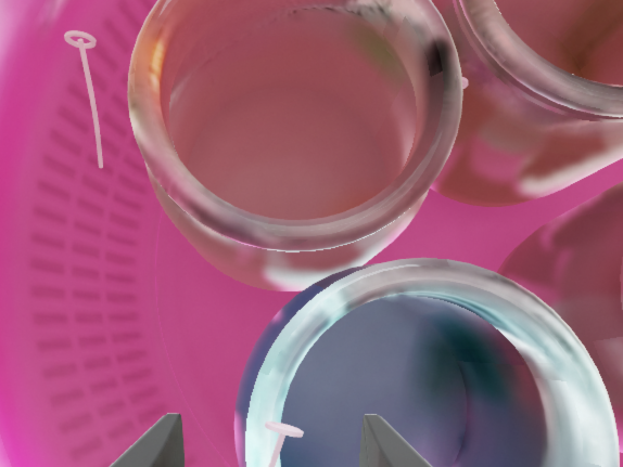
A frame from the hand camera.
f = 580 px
left or right to line up w/ pixel (510, 452)? Answer: right
You're looking through the wrist camera. How would you move to aim straight at pixel (193, 31)? Answer: left by 0.8 in and up by 2.7 in
Tell me which way, left or right, the TCP should go for pixel (477, 87). Answer: right
